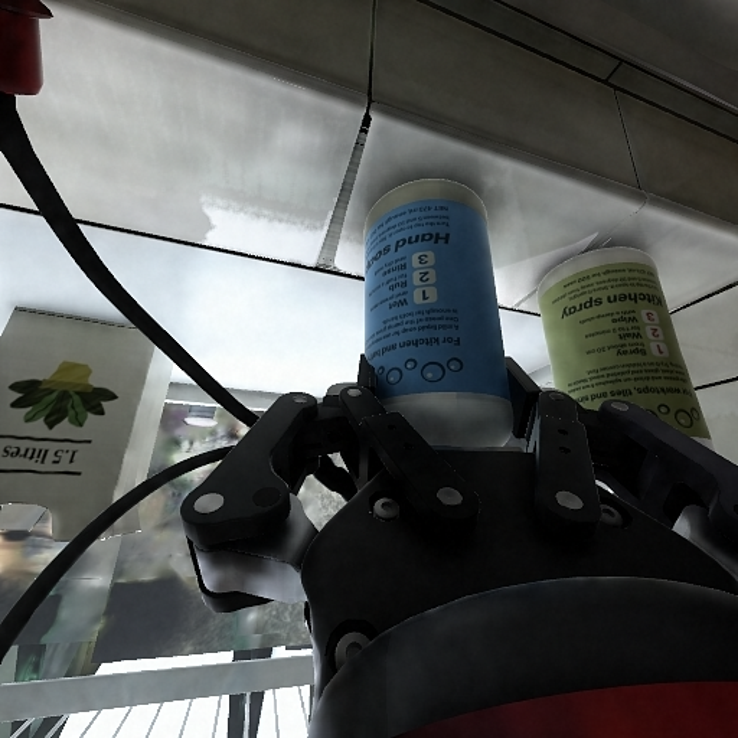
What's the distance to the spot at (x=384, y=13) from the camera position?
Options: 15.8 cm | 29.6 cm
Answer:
15.8 cm
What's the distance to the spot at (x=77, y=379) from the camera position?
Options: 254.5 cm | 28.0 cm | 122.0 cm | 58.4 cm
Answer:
28.0 cm
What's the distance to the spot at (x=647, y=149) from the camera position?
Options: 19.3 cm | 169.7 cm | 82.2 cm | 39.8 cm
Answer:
19.3 cm
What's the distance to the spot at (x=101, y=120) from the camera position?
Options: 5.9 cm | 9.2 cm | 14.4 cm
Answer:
14.4 cm
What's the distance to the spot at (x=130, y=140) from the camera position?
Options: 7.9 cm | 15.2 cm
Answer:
15.2 cm
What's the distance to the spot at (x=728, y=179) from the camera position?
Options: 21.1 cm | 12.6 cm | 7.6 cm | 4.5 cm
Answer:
21.1 cm
